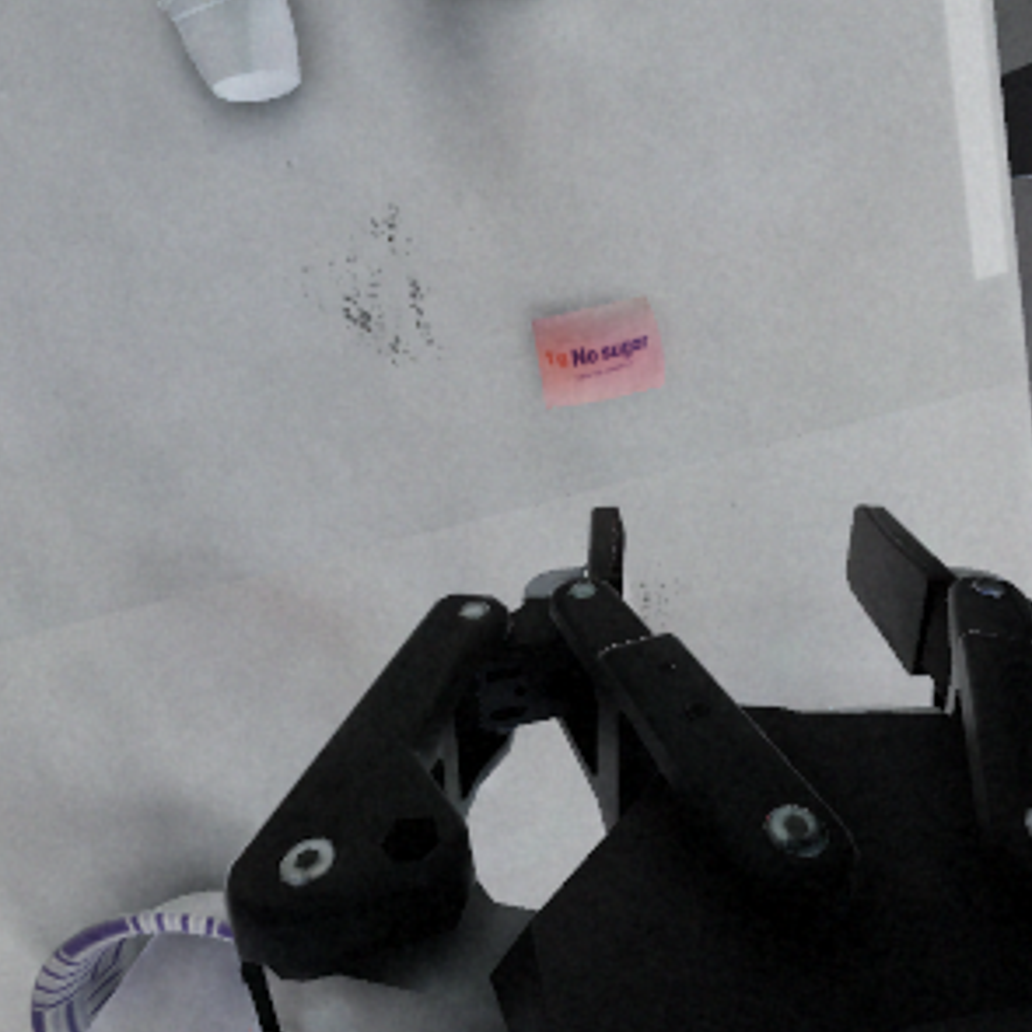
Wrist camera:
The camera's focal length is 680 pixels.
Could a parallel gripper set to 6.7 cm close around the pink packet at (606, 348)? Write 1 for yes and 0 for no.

1

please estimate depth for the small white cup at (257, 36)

20.9 cm.

